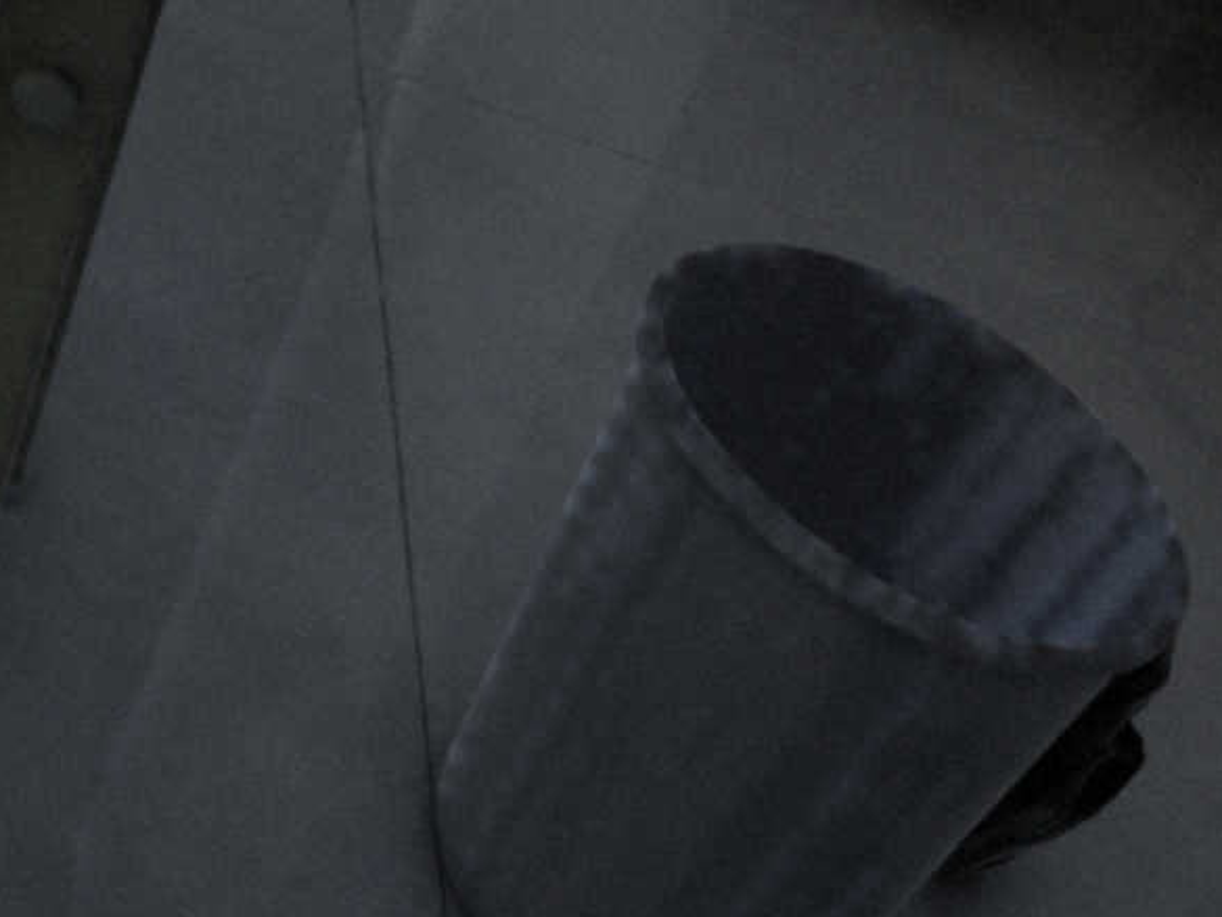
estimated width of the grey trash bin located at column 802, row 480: 192 millimetres.
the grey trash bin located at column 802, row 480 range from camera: 814 millimetres.
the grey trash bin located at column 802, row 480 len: 315 millimetres.
